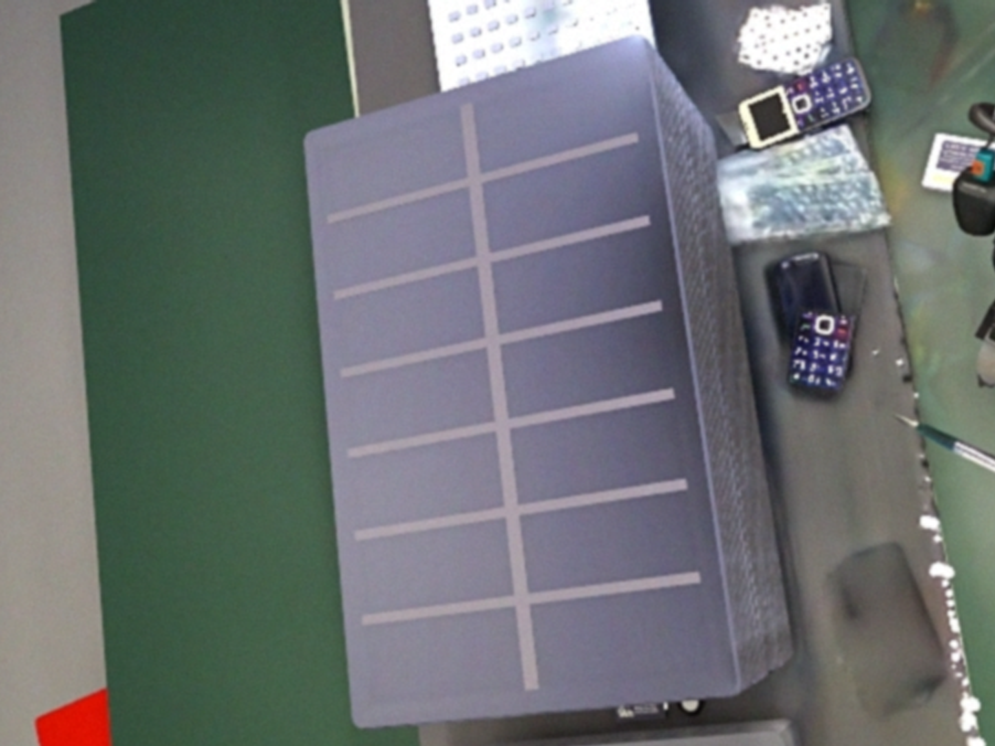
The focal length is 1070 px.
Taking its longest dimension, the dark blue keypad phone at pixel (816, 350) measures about 7.6 centimetres.
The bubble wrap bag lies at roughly 99.0 centimetres from the camera.
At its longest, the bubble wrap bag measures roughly 14.5 centimetres.
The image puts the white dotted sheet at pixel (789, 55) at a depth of 103.6 centimetres.
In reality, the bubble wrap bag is 9.7 centimetres wide.
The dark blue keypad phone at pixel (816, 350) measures 5.4 centimetres across.
